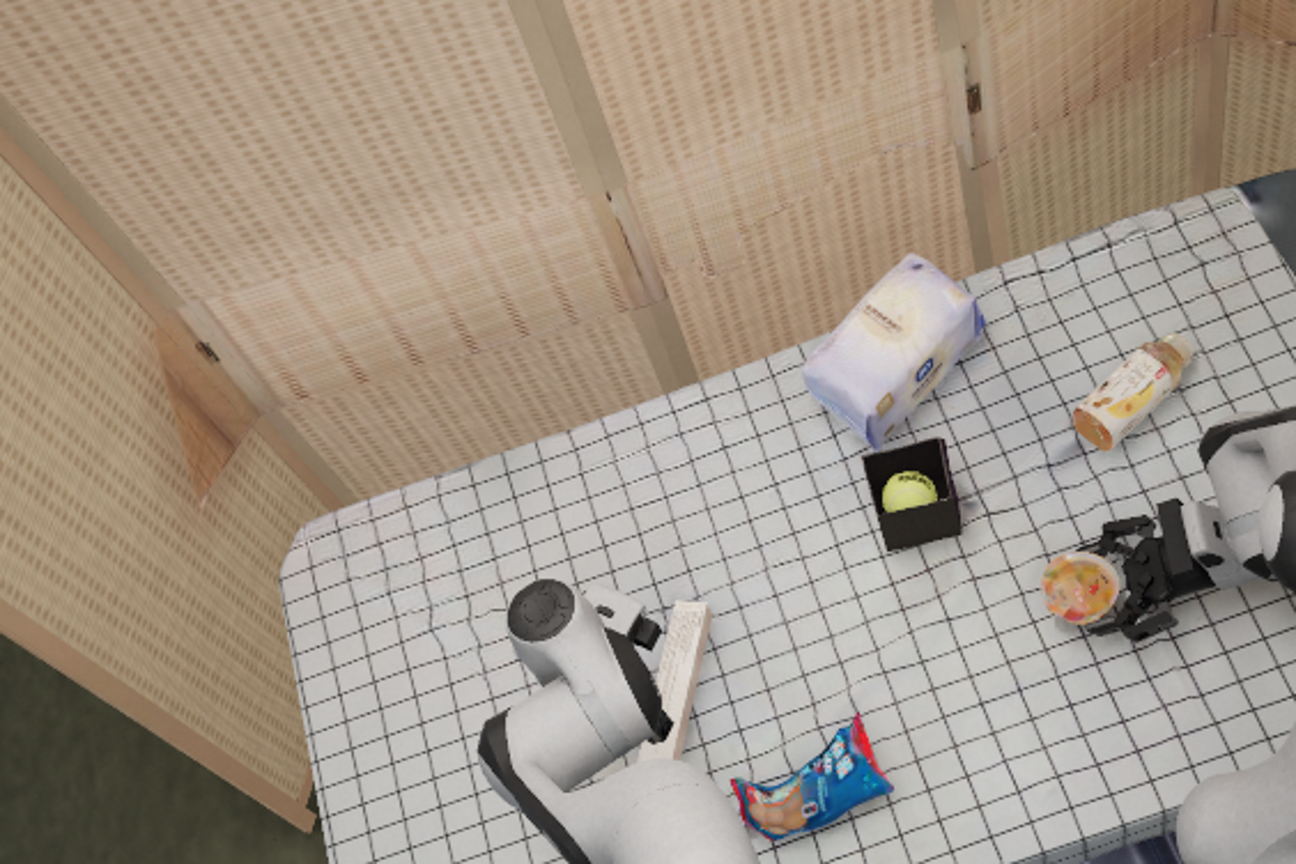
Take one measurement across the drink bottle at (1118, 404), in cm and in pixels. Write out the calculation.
Actual size ≈ 15.6 cm
Opposite edges: (1084, 436), (1176, 350)
Size in the image = √((1176 - 1084)² + (436 - 350)²) = 126 px
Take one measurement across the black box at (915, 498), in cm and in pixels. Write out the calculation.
Actual size ≈ 12.7 cm
Opposite edges: (902, 446), (926, 542)
Size in the image = √((926 - 902)² + (542 - 446)²) = 99 px
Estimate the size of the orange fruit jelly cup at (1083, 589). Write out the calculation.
Actual size ≈ 8.9 cm
Opposite edges: (1045, 570), (1114, 604)
Size in the image = √((1114 - 1045)² + (604 - 570)²) = 77 px
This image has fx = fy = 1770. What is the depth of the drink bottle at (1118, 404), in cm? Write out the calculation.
Distance from the camera = focal length × actual size / size in the image = 1770 × 15.6 / 126 = 219.1 cm
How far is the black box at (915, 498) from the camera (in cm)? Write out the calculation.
Distance from the camera = focal length × actual size / size in the image = 1770 × 12.7 / 99 = 227.1 cm
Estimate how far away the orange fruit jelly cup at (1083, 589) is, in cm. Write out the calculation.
Distance from the camera = focal length × actual size / size in the image = 1770 × 8.9 / 77 = 204.6 cm
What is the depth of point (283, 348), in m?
2.568
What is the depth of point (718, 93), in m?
2.274
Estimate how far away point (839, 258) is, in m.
2.685
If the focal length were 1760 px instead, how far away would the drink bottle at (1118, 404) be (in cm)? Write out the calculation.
Distance from the camera = focal length × actual size / size in the image = 1760 × 15.6 / 126 = 217.9 cm
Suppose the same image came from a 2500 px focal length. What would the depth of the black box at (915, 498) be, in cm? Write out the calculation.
Distance from the camera = focal length × actual size / size in the image = 2500 × 12.7 / 99 = 320.7 cm
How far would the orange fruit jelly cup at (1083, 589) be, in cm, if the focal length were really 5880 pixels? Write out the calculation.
Distance from the camera = focal length × actual size / size in the image = 5880 × 8.9 / 77 = 679.6 cm
